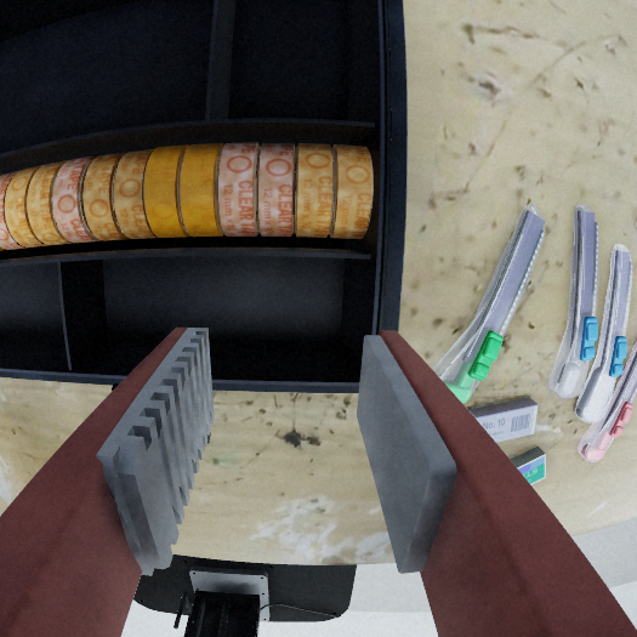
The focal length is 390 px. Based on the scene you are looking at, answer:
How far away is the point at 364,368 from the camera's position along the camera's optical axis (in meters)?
0.072

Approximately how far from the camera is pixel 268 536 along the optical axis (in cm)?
27.0

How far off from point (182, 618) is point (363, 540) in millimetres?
1420

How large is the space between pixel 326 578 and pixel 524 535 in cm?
87.3

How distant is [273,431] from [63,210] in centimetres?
18.7

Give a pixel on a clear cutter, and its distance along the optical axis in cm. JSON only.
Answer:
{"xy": [573, 348], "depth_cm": 23.7}

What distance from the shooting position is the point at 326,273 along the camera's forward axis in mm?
163

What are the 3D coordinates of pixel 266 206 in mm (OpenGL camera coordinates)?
(-17, 36, -122)

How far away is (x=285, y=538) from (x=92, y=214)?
267 mm

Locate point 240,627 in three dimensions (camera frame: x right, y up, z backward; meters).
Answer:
(-0.149, -0.628, -0.601)

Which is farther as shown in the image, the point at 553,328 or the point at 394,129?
the point at 553,328

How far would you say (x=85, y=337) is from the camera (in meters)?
0.140

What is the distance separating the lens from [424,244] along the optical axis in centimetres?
22.9

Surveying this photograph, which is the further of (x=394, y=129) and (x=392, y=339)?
(x=394, y=129)

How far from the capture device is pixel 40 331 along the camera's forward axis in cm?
15.9

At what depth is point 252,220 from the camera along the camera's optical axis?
0.124 metres

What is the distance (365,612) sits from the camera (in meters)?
1.161

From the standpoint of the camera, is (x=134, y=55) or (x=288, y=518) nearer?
(x=134, y=55)
